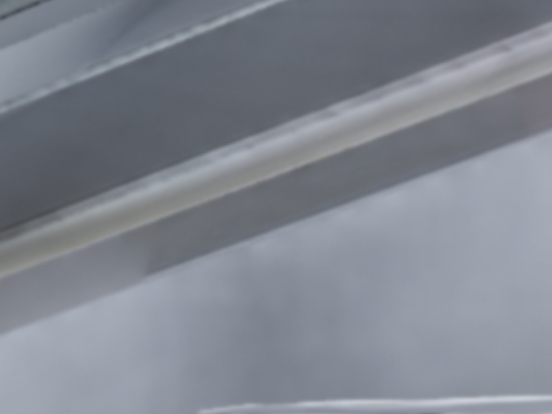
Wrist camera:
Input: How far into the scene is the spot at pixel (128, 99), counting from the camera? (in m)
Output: It's about 0.389 metres away.
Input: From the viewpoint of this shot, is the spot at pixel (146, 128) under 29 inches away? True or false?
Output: True.
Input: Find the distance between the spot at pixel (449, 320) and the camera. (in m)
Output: 0.210 metres from the camera.
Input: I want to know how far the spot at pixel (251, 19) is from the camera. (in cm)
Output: 43.7 centimetres, roughly.
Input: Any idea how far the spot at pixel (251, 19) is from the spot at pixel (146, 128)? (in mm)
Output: The distance is about 113 millimetres.
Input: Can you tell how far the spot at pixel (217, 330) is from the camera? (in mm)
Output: I'd estimate 214 millimetres.
